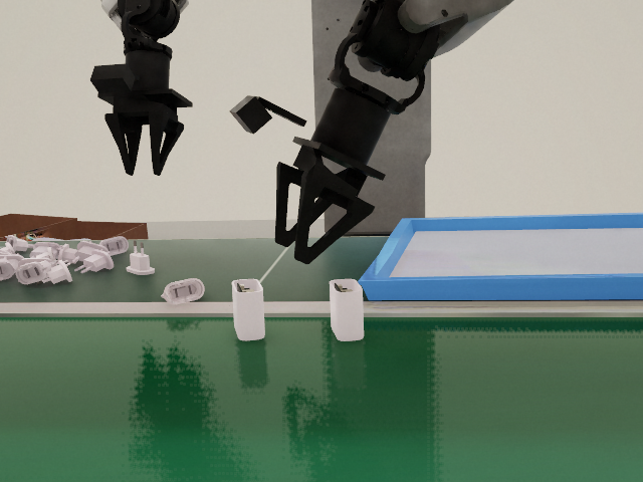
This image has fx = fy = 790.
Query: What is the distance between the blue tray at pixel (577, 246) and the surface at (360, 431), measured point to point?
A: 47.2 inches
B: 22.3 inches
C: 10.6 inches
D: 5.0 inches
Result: B
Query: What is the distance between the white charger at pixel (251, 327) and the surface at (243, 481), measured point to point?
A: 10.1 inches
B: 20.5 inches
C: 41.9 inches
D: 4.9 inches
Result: A
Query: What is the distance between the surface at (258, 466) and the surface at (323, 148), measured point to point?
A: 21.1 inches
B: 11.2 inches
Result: B
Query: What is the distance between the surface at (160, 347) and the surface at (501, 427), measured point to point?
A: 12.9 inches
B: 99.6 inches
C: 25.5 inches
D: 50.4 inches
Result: A
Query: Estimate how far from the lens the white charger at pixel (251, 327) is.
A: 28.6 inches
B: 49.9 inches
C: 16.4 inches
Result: A
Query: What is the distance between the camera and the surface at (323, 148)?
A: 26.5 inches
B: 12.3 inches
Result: A
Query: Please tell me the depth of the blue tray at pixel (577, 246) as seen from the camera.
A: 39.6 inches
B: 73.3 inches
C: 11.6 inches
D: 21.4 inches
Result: A
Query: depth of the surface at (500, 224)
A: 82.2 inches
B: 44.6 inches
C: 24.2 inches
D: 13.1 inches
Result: B
